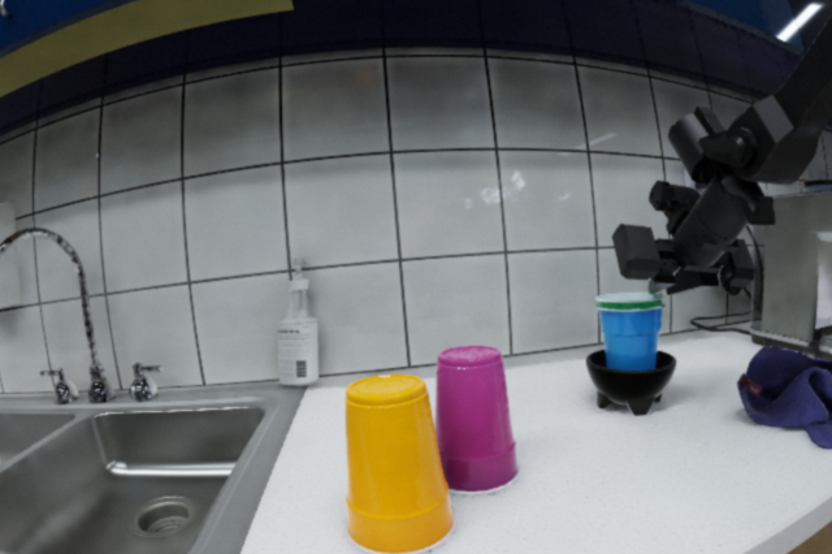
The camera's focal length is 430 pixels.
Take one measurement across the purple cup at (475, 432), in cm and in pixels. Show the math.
Real size ~ 13.5 cm
Endpoints: (460, 347), (486, 494)
Size in pixels = sqrt((486 - 460)**2 + (494 - 347)**2) = 149 px
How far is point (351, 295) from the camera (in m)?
0.77
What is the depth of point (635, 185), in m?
0.81
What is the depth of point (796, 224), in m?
0.55
